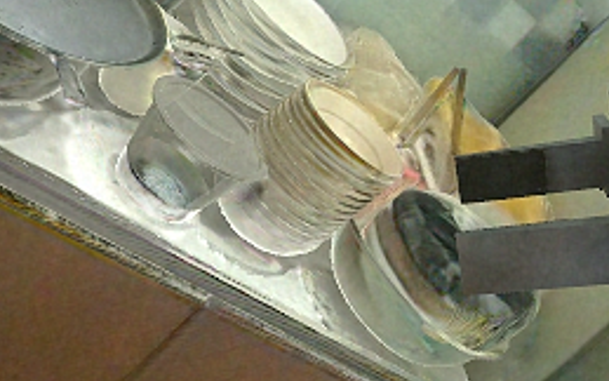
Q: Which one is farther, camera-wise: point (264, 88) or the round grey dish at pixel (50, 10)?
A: point (264, 88)
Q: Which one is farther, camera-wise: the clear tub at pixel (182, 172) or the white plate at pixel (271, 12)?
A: white plate
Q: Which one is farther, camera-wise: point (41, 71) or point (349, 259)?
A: point (349, 259)
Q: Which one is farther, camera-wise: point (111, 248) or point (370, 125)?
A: point (370, 125)
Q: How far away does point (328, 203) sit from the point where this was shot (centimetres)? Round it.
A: 94
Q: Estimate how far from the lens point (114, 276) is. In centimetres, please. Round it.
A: 92
